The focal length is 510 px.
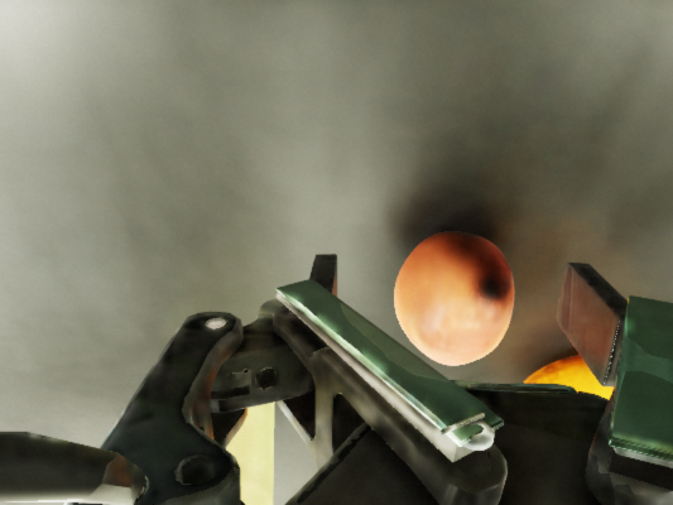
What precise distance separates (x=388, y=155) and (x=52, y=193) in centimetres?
12.1

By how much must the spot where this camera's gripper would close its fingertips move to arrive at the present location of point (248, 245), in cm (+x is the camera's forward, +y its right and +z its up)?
(2.5, -7.2, 0.9)

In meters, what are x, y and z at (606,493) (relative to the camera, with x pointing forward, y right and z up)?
(0.072, 0.039, -0.035)

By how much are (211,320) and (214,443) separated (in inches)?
1.62

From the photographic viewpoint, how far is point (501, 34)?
13.6 centimetres

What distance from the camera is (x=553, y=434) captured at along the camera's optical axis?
88mm

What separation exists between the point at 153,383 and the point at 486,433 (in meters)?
0.061

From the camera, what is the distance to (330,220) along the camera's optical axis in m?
0.188

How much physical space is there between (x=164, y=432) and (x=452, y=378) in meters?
0.199

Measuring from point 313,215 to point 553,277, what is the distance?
0.100 metres

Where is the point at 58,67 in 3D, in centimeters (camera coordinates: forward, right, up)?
(15.1, -8.1, 5.4)

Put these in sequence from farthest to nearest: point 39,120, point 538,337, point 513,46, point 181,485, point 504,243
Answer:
point 538,337
point 504,243
point 39,120
point 513,46
point 181,485

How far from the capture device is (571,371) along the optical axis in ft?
0.725

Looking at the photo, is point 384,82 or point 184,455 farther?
point 384,82

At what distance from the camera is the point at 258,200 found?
0.599 feet

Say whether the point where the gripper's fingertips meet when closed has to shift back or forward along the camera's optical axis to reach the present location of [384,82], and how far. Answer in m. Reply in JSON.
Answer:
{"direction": "back", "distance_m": 0.026}

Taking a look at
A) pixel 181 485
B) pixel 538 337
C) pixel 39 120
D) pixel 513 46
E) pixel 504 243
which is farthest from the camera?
pixel 538 337

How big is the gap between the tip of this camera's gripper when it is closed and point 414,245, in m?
0.023

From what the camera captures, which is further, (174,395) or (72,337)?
(72,337)

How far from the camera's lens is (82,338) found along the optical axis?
0.252 meters

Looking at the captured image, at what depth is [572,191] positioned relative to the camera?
0.172m

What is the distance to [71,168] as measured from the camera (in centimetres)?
17.8

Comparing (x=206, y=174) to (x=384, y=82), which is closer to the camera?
(x=384, y=82)

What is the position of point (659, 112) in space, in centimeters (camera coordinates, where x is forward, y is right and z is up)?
(14.9, 9.7, 4.2)

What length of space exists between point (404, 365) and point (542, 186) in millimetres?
109

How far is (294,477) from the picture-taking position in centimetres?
36.3

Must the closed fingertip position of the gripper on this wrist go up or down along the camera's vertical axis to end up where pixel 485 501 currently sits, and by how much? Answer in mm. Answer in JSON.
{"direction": "down", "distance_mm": 28}
